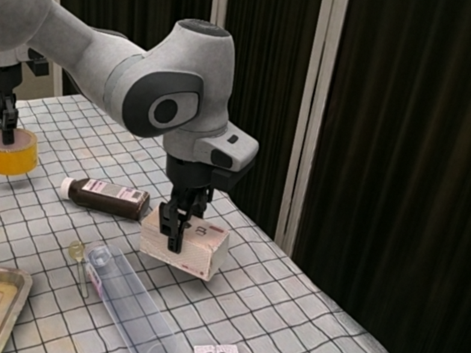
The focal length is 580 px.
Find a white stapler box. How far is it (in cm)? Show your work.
Pixel: (201, 249)
Edges: (173, 265), (194, 215)
Size in pixels = sqrt((194 - 173)^2 + (265 - 215)^2) = 54 px
Physical size: about 8.4 cm
Depth = focal length * physical size / size in pixels = 580 * 8.4 / 54 = 90.2 cm
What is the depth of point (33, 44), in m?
0.69
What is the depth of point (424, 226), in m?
1.26
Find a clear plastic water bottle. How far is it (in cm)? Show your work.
Pixel: (107, 273)
Edges: (111, 317), (149, 294)
Size in pixels = sqrt((149 - 111)^2 + (317 - 294)^2) = 44 px
Physical size: about 6.1 cm
Depth = focal length * physical size / size in pixels = 580 * 6.1 / 44 = 80.4 cm
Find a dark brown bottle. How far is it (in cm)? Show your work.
Pixel: (79, 192)
Edges: (68, 188), (148, 208)
Size in pixels = sqrt((148 - 68)^2 + (208 - 188)^2) = 82 px
Physical size: about 15.4 cm
Depth = focal length * physical size / size in pixels = 580 * 15.4 / 82 = 108.9 cm
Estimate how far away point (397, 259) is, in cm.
132.0
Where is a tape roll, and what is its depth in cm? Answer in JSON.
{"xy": [11, 165], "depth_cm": 108.7}
